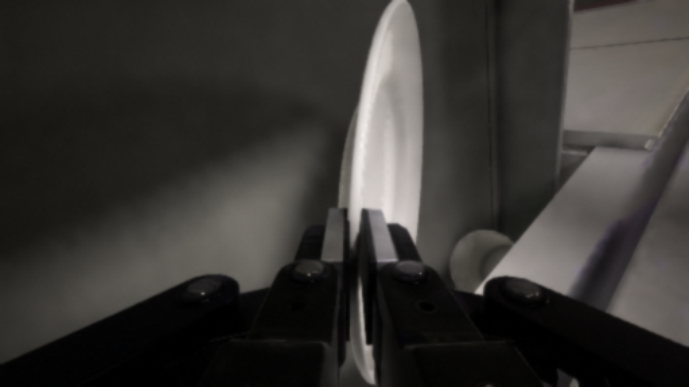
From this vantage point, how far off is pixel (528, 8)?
0.310 m
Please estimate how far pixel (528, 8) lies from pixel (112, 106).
0.359 m
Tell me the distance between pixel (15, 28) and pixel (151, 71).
0.045 m
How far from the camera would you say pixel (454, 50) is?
0.301 m
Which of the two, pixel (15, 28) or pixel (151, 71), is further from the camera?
Pixel (151, 71)
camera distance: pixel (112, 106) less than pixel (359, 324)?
No
